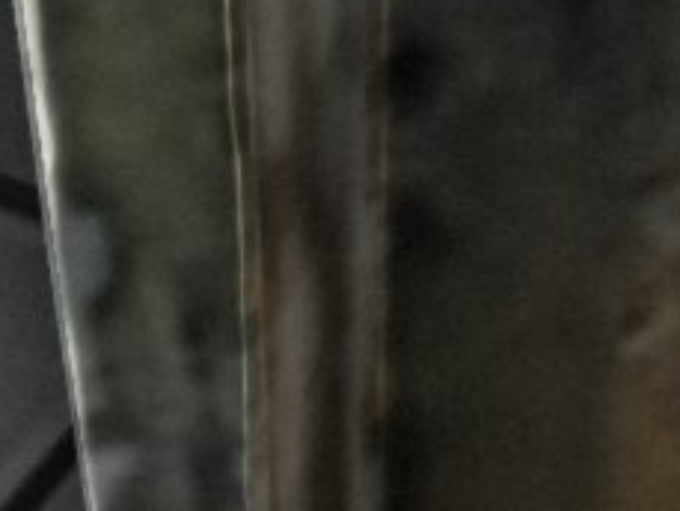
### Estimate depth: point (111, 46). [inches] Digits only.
4.6

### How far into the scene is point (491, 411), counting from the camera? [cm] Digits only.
16.5

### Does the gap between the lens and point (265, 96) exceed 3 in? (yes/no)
yes

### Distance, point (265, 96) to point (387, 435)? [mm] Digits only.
48

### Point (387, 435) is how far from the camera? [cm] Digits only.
16.4

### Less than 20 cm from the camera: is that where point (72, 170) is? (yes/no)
yes

